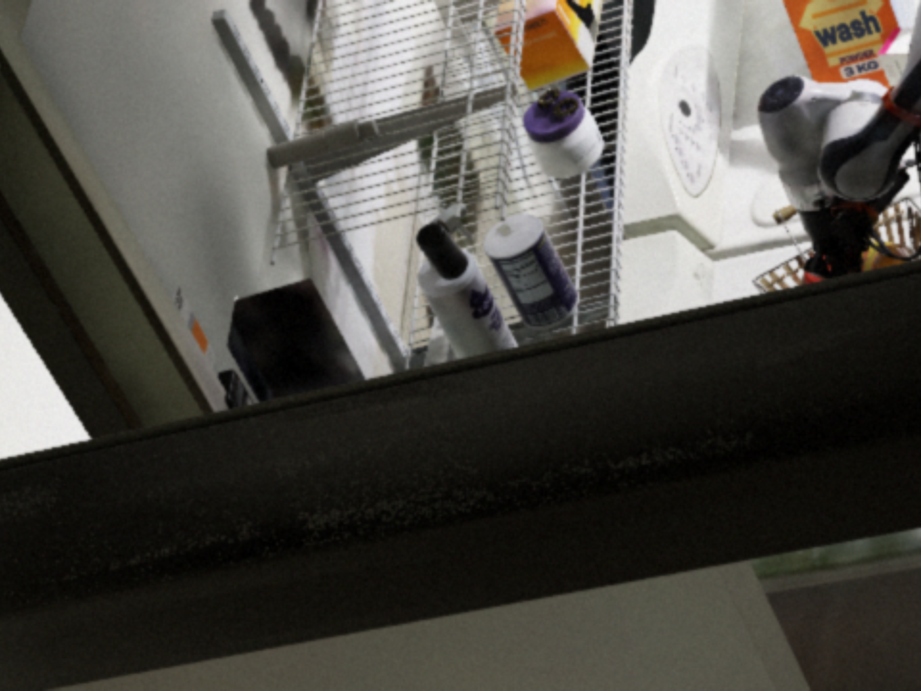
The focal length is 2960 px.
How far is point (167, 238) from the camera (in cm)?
343.2
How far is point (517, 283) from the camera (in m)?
3.96
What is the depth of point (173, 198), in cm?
347.9
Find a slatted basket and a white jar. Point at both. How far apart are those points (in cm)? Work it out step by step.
Slatted basket: pixel (791, 214), depth ≈ 426.1 cm
White jar: pixel (568, 158), depth ≈ 420.4 cm
Difference across the image ≈ 33.3 cm
Depth difference = 426.1 − 420.4 = 5.7 cm
Straight-line distance = √(difference across the image² + depth difference²) = √(33.3² + 5.7²) = 33.8 cm
